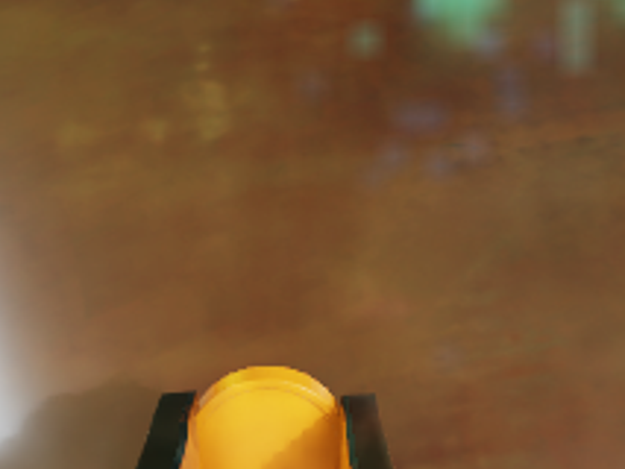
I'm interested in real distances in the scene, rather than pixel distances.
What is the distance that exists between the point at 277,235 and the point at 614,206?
0.339 ft

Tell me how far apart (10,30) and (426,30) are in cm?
15.2

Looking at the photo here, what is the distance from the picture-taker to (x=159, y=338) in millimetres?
236

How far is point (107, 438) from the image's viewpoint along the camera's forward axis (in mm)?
223

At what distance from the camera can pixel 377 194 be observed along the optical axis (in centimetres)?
25.4

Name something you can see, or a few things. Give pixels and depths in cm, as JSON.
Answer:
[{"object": "orange disc", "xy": [286, 464], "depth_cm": 15.0}]

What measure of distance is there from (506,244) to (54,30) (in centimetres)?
18.0

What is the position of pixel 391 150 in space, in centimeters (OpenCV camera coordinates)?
(2.5, -2.6, 26.1)

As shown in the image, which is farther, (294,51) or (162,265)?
(294,51)

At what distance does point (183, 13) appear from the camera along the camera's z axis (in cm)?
29.4

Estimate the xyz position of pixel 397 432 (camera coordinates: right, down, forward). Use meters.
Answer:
(0.024, 0.056, 0.218)

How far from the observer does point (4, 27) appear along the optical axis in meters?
0.30

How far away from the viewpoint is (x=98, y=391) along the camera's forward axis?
230mm

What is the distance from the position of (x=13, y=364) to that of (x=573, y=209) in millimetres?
178

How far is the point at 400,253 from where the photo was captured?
0.24m

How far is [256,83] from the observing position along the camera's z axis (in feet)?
0.91

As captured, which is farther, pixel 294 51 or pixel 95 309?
pixel 294 51
